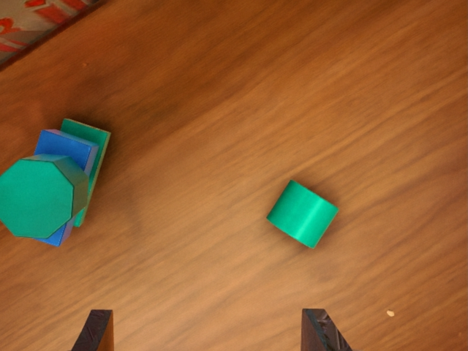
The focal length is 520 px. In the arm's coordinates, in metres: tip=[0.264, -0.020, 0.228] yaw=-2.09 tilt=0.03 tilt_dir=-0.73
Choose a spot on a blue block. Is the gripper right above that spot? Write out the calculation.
Blue block: pixel (52, 139)
Spot straight below the gripper: (196, 233)
Gap right in the picture ≈ -0.081 m
Gap up in the picture ≈ 0.062 m
Picture right, in the arm's axes = (cos(yaw), sin(yaw)) = (cos(-2.09), sin(-2.09)) = (-0.496, -0.868)
Picture up, in the arm's axes = (-sin(yaw), cos(yaw)) = (0.868, -0.496)
Move = gap right × picture right + gap up × picture up = -0.081 × (-0.496, -0.868) + 0.062 × (0.868, -0.496) = (0.094, 0.040) m
Target = tip + move = (0.264, -0.020) + (0.094, 0.040) = (0.358, 0.020) m
Distance to move = √(0.094² + 0.040²) = 0.102 m
Lined up (within 0.02 m)? 0.102 ≥ 0.02, so no
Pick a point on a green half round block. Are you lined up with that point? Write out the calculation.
Green half round block: pixel (303, 219)
Spot straight below the gripper: (196, 233)
Gap right in the picture ≈ 0.065 m
Gap up in the picture ≈ 0.014 m
Picture right, in the arm's axes = (cos(yaw), sin(yaw)) = (cos(-2.09), sin(-2.09)) = (-0.496, -0.868)
Picture up, in the arm's axes = (-sin(yaw), cos(yaw)) = (0.868, -0.496)
Move = gap right × picture right + gap up × picture up = 0.065 × (-0.496, -0.868) + 0.014 × (0.868, -0.496) = (-0.020, -0.063) m
Target = tip + move = (0.264, -0.020) + (-0.020, -0.063) = (0.244, -0.083) m
Distance to move = √((-0.020)² + (-0.063)²) = 0.066 m
Lined up (within 0.02 m)? 0.066 ≥ 0.02, so no
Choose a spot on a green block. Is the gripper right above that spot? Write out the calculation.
Green block: pixel (28, 192)
Spot straight below the gripper: (196, 233)
Gap right in the picture ≈ -0.082 m
Gap up in the picture ≈ 0.038 m
Picture right, in the arm's axes = (cos(yaw), sin(yaw)) = (cos(-2.09), sin(-2.09)) = (-0.496, -0.868)
Picture up, in the arm's axes = (-sin(yaw), cos(yaw)) = (0.868, -0.496)
Move = gap right × picture right + gap up × picture up = -0.082 × (-0.496, -0.868) + 0.038 × (0.868, -0.496) = (0.074, 0.052) m
Target = tip + move = (0.264, -0.020) + (0.074, 0.052) = (0.338, 0.032) m
Distance to move = √(0.074² + 0.052²) = 0.090 m
Lined up (within 0.02 m)? 0.090 ≥ 0.02, so no
